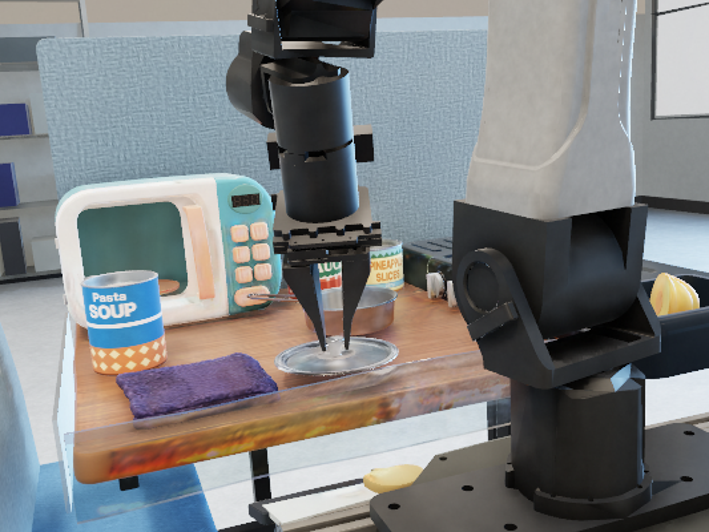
As the crow flies, the surface at (526, 123) to the silver pot lid located at (337, 355) is 11.9 in.
The vector from the surface at (552, 454) to the surface at (498, 498) has a length of 1.6 in.
In this image, the depth of the surface at (498, 498) is roughly 14.0 in.
The silver pot lid located at (337, 355) sits 22.7 in from the camera.
Compared with the surface at (552, 454), the surface at (683, 307) is farther from the lens by 9.9 in.
